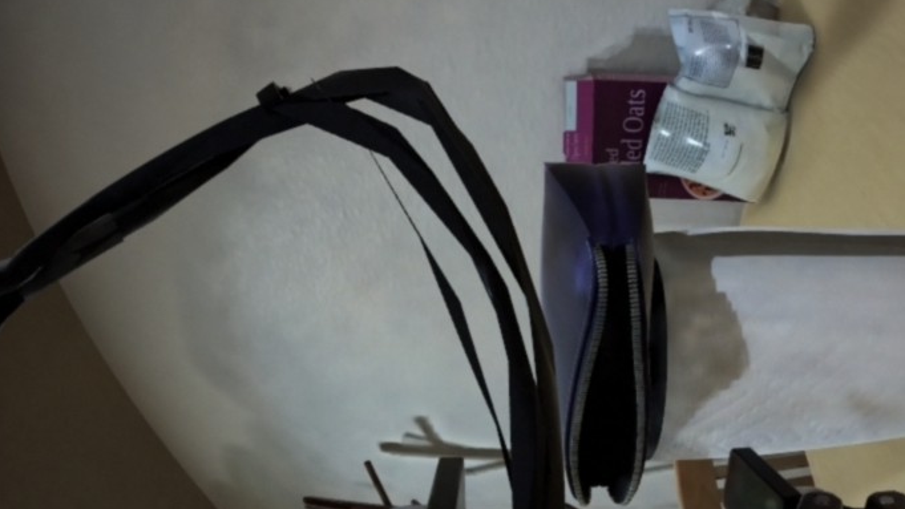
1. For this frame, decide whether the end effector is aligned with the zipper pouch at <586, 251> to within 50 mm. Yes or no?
no
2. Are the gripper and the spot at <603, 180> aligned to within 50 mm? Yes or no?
no
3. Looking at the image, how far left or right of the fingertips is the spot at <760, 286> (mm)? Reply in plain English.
To line the gripper up with the spot at <760, 286>, it needs to move 97 mm right.
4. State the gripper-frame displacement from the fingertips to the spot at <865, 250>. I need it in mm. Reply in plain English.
Getting the fingertips onto the spot at <865, 250> requires moving 191 mm right, 76 mm up and 105 mm forward.
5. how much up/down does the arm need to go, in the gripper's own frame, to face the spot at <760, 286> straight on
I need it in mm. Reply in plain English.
From the hand camera's perspective, the spot at <760, 286> is offset from the gripper centerline by 54 mm up.
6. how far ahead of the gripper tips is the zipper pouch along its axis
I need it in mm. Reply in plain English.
Along the gripper's pointing direction, the zipper pouch lies ahead of the fingertips by 50 mm.
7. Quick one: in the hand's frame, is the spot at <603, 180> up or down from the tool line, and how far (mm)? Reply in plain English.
The up/down offset of the spot at <603, 180> from the tool axis, in the gripper's own frame, is 104 mm up.
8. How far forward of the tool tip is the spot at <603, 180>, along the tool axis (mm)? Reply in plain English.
Along the tool axis, the spot at <603, 180> sits beyond the tool tip by 93 mm.
